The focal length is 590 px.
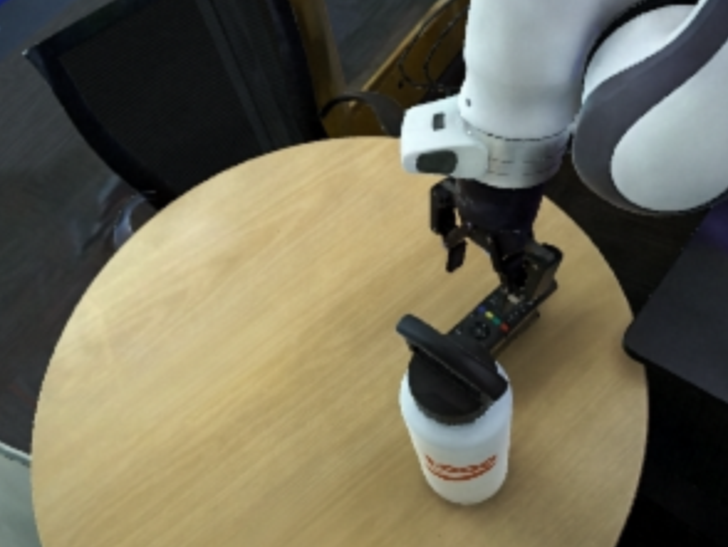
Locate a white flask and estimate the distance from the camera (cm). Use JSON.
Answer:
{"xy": [456, 476], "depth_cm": 52.6}

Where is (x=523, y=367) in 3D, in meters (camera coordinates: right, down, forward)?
(0.185, 0.109, 0.688)

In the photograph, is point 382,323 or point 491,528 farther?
point 382,323

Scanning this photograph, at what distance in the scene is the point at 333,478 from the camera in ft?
2.16

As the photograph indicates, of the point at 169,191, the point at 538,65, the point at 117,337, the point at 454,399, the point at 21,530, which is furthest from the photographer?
the point at 169,191

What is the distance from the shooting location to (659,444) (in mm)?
1241

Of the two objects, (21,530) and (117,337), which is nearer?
(117,337)

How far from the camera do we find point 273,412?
0.71 metres

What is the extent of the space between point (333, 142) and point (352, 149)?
4.0 cm

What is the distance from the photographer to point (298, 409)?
0.71 metres

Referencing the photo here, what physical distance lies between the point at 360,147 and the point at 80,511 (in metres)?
0.63

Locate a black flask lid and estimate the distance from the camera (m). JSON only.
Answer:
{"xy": [454, 392], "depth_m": 0.439}

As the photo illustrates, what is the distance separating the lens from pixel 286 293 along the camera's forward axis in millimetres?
806

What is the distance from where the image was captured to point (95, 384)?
0.78 m

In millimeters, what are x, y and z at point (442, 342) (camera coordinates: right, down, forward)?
(54, 48, 412)

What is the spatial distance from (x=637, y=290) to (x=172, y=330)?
1.12 m

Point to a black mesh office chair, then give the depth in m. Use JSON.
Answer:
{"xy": [130, 92], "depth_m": 1.015}

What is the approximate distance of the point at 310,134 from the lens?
4.114 feet

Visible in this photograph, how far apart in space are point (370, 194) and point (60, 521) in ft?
1.90

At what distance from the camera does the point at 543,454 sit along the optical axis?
0.63 meters
